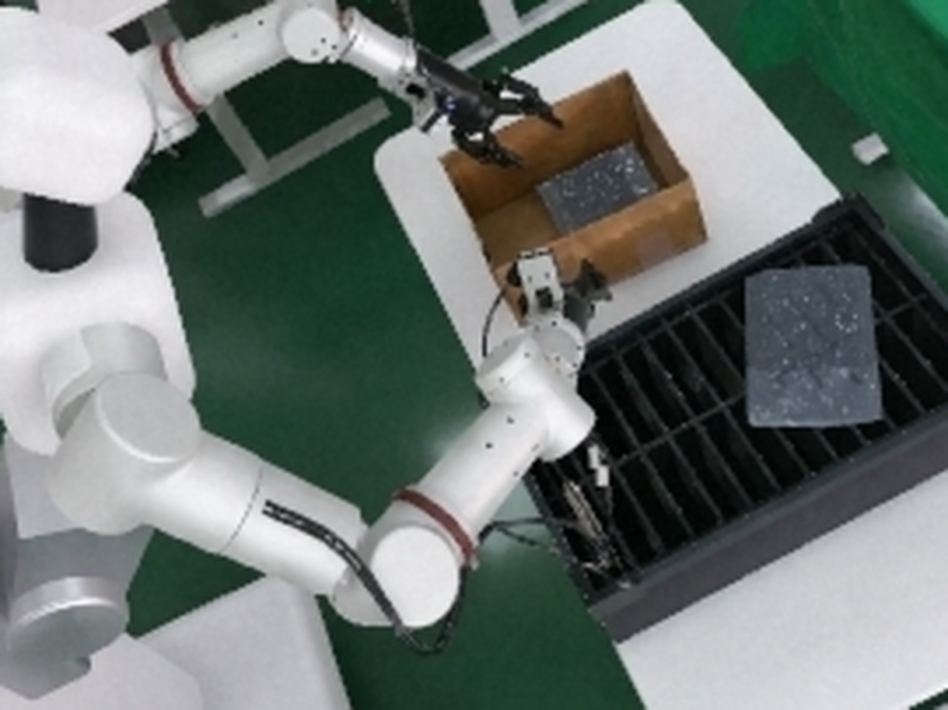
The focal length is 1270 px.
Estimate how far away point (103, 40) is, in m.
1.13
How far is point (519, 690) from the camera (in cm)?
234.9
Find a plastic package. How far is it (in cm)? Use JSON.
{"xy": [792, 327], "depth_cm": 158.0}
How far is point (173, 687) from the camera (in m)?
2.17
